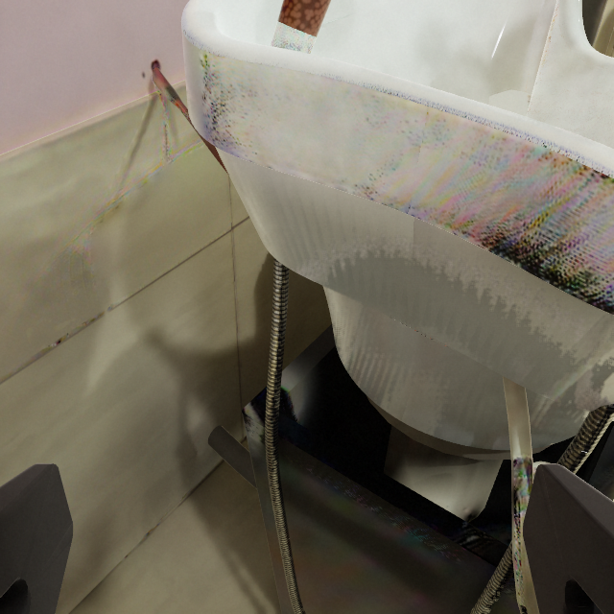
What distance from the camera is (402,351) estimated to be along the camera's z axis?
472mm

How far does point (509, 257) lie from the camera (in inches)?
11.47

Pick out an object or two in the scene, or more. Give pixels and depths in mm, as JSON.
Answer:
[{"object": "metal hose", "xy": [295, 595], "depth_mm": 722}]

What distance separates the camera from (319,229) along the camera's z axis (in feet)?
1.258

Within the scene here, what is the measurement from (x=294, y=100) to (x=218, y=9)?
0.110 m

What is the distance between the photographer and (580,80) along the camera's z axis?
597mm

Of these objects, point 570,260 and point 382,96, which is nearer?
point 570,260

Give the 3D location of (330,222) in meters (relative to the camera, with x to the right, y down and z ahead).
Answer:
(0.014, -0.050, 0.373)

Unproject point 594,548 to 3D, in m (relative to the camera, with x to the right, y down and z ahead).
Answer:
(0.032, 0.027, 0.070)

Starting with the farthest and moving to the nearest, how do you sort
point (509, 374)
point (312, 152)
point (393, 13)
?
1. point (393, 13)
2. point (509, 374)
3. point (312, 152)

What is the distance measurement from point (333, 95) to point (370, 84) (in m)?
0.021

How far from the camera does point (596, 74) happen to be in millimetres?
588

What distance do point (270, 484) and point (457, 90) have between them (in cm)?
45.4

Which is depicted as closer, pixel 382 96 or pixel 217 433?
pixel 382 96

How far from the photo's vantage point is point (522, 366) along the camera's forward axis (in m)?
0.352

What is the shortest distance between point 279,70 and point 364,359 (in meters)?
0.257

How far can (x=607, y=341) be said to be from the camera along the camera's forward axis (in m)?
0.288

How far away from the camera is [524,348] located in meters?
0.339
